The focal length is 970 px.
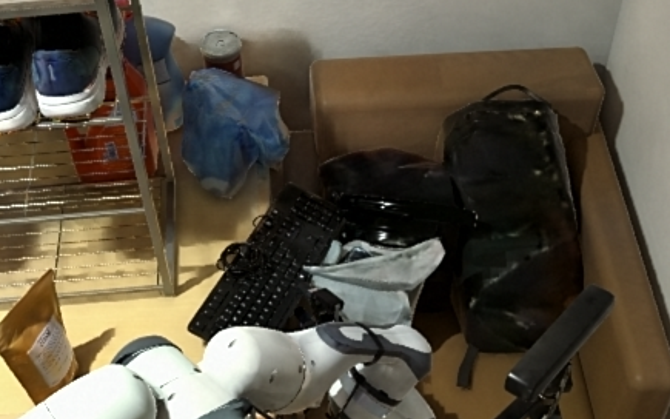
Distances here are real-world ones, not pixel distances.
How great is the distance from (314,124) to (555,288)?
0.60 m

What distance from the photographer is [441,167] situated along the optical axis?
1.96 metres

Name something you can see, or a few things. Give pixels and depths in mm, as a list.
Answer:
- black keyboard (270, 273): 1747 mm
- blue plastic bag (224, 137): 1873 mm

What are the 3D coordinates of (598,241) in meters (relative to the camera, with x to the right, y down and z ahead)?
(0.499, 0.063, 1.884)

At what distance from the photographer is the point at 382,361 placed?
140.2 cm

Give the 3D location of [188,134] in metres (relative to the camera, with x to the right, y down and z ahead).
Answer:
(-0.291, -0.147, 1.920)

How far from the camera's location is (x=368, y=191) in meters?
1.94

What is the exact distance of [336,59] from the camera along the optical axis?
2.09 m

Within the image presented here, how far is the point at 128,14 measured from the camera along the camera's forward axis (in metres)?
1.87

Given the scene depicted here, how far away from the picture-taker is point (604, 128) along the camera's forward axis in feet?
7.32

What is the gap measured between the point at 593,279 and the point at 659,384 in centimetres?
28.4

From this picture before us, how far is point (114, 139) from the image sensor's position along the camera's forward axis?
1859mm

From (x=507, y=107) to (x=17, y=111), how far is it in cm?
94.4

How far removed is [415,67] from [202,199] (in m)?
0.53

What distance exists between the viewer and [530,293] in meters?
1.94

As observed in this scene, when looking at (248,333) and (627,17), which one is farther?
(627,17)

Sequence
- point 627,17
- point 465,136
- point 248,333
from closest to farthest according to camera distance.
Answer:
point 248,333
point 465,136
point 627,17
